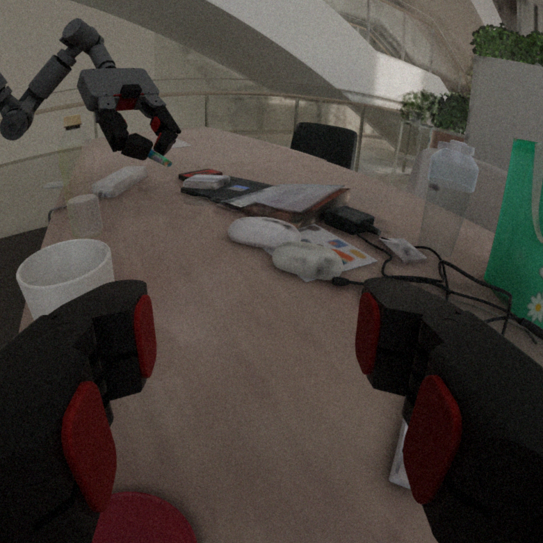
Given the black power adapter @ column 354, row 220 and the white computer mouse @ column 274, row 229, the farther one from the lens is the black power adapter.
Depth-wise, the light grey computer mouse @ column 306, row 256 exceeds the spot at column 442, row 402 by 37 cm.
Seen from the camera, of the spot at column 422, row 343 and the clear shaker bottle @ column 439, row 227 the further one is the clear shaker bottle @ column 439, row 227.
